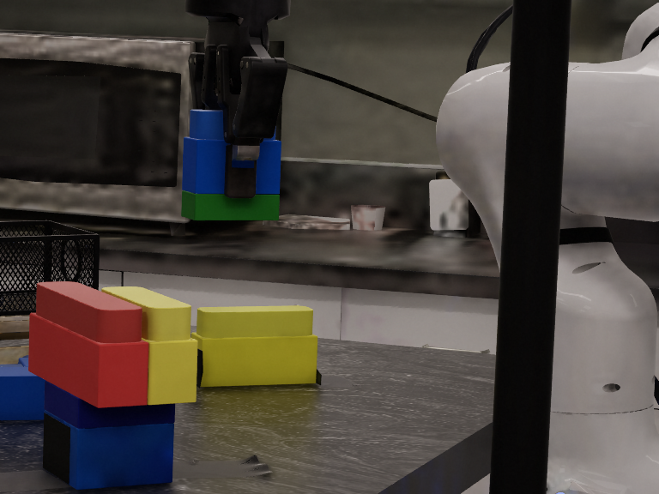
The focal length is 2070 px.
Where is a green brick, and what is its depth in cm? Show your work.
Location: (234, 206)
Endpoints: (182, 205), (278, 208)
Size in pixels = √((278 − 182)² + (208 − 205)²) = 96 px
Actual size ≈ 6.9 cm
Depth = focal length × actual size ÷ size in pixels = 2070 × 6.9 ÷ 96 = 148.8 cm
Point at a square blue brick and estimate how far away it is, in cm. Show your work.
Location: (105, 461)
Endpoints: (104, 487), (110, 427)
Size in pixels = √((110 − 104)² + (487 − 427)²) = 60 px
Actual size ≈ 3.8 cm
Depth = focal length × actual size ÷ size in pixels = 2070 × 3.8 ÷ 60 = 131.1 cm
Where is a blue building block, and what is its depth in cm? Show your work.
Location: (208, 153)
Endpoints: (204, 193), (207, 109)
Size in pixels = √((207 − 204)² + (193 − 109)²) = 84 px
Actual size ≈ 5.9 cm
Depth = focal length × actual size ÷ size in pixels = 2070 × 5.9 ÷ 84 = 145.4 cm
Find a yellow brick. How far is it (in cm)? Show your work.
Location: (228, 340)
Endpoints: (255, 306), (257, 384)
Size in pixels = √((257 − 255)² + (384 − 306)²) = 78 px
Actual size ≈ 6.3 cm
Depth = focal length × actual size ÷ size in pixels = 2070 × 6.3 ÷ 78 = 167.2 cm
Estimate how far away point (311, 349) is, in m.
1.64
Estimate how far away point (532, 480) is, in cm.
122.2
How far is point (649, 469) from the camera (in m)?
1.48
